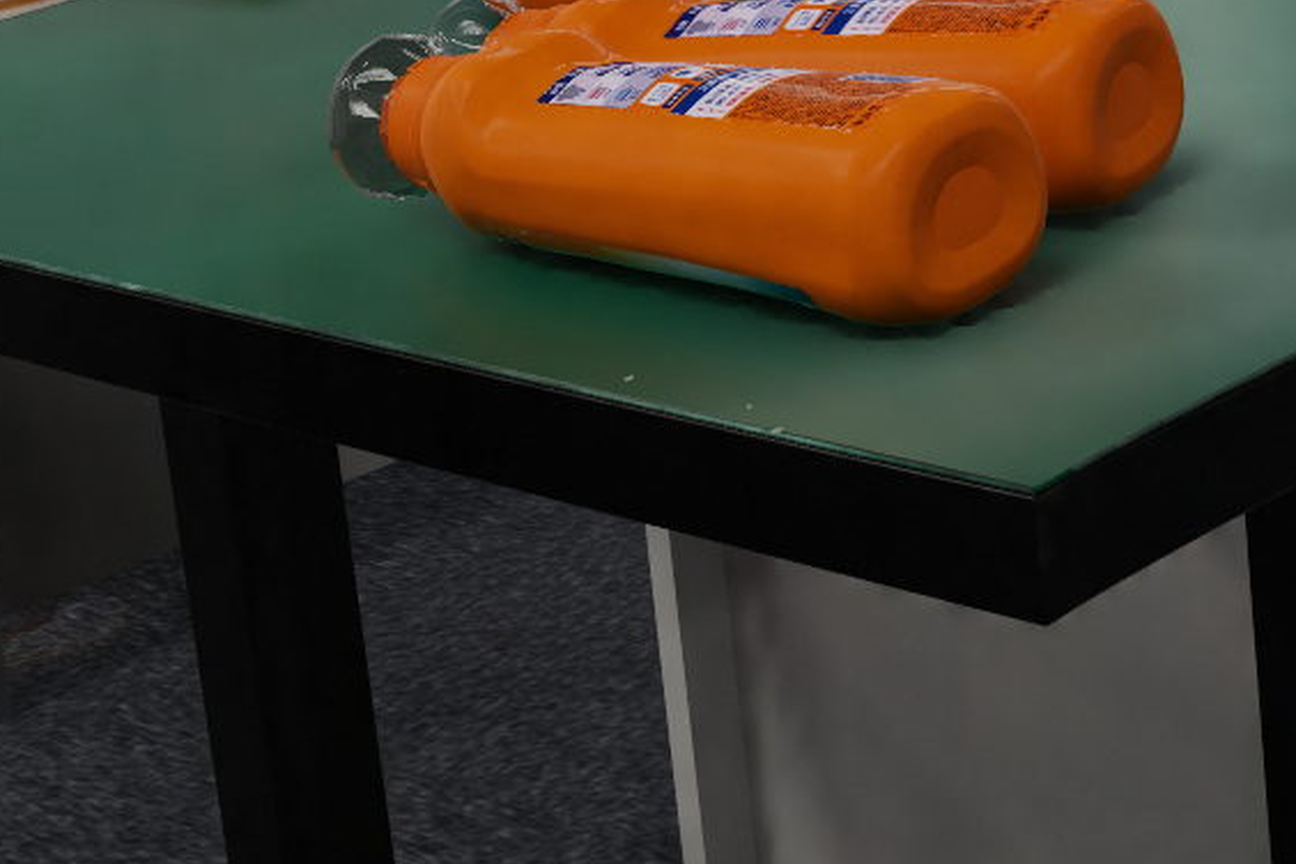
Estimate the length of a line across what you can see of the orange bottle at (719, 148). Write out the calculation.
Real size ≈ 7.6 cm
Endpoints: (702, 280), (731, 64)
Apparent size = √((731 − 702)² + (280 − 64)²) = 218 px
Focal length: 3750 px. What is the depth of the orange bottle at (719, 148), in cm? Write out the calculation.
Distance from the camera = focal length × real size / apparent size = 3750 × 7.6 / 218 = 130.7 cm
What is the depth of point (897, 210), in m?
1.176
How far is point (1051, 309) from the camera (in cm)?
121.3
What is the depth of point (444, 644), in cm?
312.4
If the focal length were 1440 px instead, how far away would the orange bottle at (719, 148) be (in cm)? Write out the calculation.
Distance from the camera = focal length × real size / apparent size = 1440 × 7.6 / 218 = 50.2 cm
